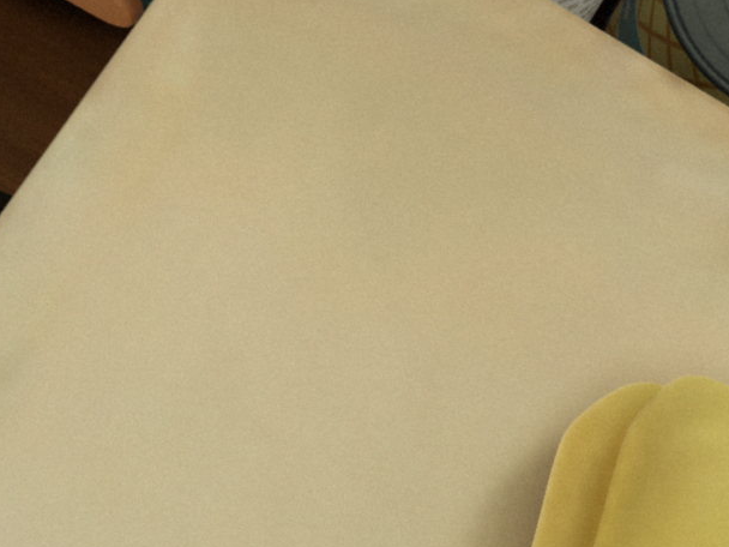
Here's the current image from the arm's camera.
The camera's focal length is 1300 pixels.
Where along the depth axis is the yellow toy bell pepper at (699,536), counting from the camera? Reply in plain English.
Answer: Judging by eye, the yellow toy bell pepper at (699,536) is 156mm from the camera.
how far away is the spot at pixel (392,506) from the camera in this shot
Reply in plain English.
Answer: From the viewpoint of this photo, the spot at pixel (392,506) is 196mm away.
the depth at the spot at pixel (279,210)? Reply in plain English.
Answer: Seen from the camera, the spot at pixel (279,210) lies at a depth of 206mm.
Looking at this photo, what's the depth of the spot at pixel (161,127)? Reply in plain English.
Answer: The spot at pixel (161,127) has a depth from the camera of 207mm.
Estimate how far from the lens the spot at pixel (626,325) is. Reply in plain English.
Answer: The spot at pixel (626,325) sits 206mm from the camera.
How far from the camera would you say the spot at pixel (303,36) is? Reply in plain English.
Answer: In this image, the depth of the spot at pixel (303,36) is roughly 213mm.
